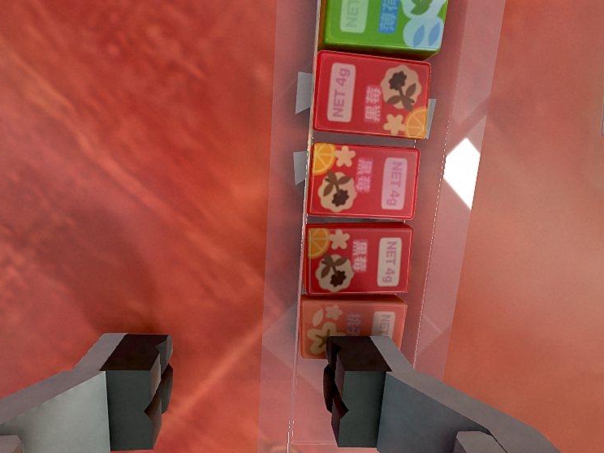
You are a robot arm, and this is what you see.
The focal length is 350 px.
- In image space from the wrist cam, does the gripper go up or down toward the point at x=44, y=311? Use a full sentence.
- In the wrist camera image, pointing straight at the point at x=44, y=311 requires the gripper to move up.
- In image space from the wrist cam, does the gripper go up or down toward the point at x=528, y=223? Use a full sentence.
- In the wrist camera image, pointing straight at the point at x=528, y=223 requires the gripper to move up.
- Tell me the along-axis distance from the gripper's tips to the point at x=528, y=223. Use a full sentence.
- Depth-wise, along the approach, the point at x=528, y=223 lies in front of the fingers by 0.7 cm.
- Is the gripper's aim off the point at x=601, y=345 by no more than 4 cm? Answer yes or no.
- No.
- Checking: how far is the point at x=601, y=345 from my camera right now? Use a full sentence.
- From where the picture was taken, the point at x=601, y=345 is about 10.1 cm away.
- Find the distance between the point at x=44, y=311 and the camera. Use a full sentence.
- The point at x=44, y=311 sits 8.8 cm from the camera.
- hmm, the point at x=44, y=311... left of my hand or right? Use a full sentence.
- To reach the point at x=44, y=311, the hand has to go left.
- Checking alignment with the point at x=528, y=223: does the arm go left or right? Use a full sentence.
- In this image, the point at x=528, y=223 sits on the gripper's right.
